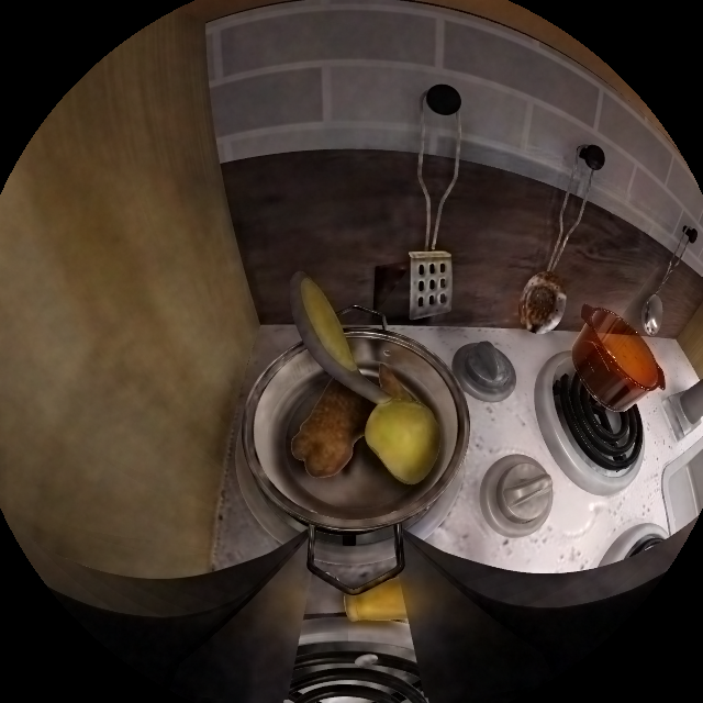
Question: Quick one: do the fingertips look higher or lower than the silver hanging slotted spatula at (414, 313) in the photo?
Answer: lower

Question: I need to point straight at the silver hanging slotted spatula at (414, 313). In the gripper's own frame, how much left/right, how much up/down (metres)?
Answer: right 0.04 m and up 0.07 m

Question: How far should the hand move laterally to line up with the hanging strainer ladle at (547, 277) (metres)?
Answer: right 0.15 m

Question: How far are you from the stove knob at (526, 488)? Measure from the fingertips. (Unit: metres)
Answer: 0.09 m

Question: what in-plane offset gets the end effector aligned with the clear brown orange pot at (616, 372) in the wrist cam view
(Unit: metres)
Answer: right 0.18 m and up 0.05 m

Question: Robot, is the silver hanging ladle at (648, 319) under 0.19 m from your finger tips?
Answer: no

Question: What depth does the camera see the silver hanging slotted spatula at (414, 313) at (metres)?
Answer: 0.17 m

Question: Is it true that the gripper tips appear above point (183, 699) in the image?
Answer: yes

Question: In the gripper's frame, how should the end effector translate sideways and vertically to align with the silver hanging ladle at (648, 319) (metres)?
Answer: right 0.36 m and up 0.09 m

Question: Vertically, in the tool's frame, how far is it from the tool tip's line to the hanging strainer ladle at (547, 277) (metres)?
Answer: up 0.11 m

